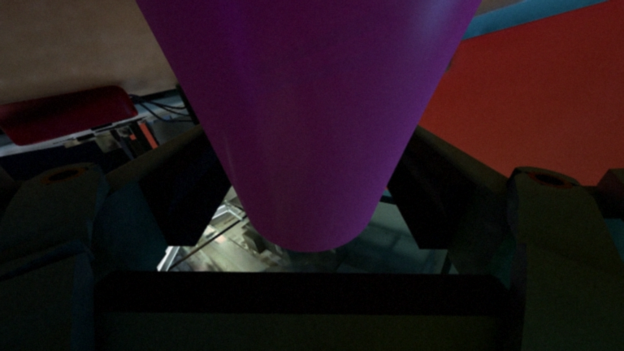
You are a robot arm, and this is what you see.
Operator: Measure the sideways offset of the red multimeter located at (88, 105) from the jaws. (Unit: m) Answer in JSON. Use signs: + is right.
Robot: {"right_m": -0.324}
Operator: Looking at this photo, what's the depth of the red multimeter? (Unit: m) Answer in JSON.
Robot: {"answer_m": 0.310}
